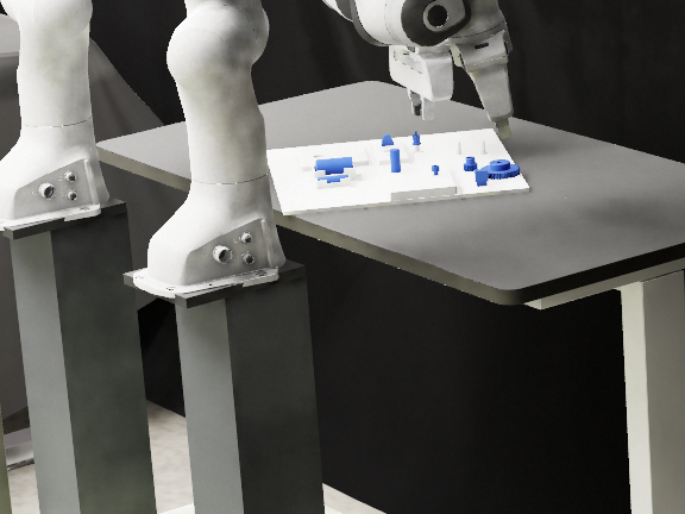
Q1. What is the depth value of the blue thick cylinder at [334, 168]?
A) 2938 cm
B) 847 cm
C) 455 cm
D) 1578 cm
A1. C) 455 cm

Q2. How far is the blue toothed disc at [504, 165] to the blue thick cylinder at [334, 168]?
A) 18 cm
B) 27 cm
C) 60 cm
D) 40 cm
A2. B) 27 cm

Q3. Guess how far the blue toothed disc at [504, 165] is from the lens.
A) 451 cm
B) 223 cm
C) 912 cm
D) 110 cm
A3. A) 451 cm

Q4. What depth does the camera see the spot at pixel [490, 243] at?
A) 197 cm
B) 419 cm
A4. B) 419 cm

Q5. Distance from camera to the spot at pixel [253, 455]: does it exceed 500 cm?
A) No
B) Yes
A5. A) No

Q6. depth from camera for the spot at pixel [283, 353]
A) 105 cm
B) 208 cm
C) 413 cm
D) 53 cm
A6. C) 413 cm

Q7. Distance from the spot at pixel [253, 108] to the spot at pixel [394, 188]?
A) 22 cm
B) 101 cm
C) 47 cm
A7. C) 47 cm

